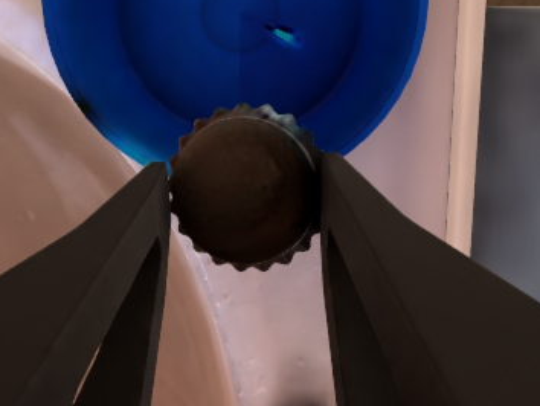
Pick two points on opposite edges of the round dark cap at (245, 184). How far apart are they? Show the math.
True size ≈ 3.2 cm
Opposite edges: (241, 271), (249, 105)
Size in pixels = √((249 − 241)² + (271 − 105)²) = 166 px
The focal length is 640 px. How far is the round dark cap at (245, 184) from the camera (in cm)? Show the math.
Distance = focal length × true size ÷ size in pixels = 640 × 3.2 ÷ 166 = 12.3 cm
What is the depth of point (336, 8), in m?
0.215
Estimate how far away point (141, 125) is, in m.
0.183
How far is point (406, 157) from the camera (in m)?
0.222
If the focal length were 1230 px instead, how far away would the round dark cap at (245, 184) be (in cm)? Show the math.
Distance = focal length × true size ÷ size in pixels = 1230 × 3.2 ÷ 166 = 23.7 cm
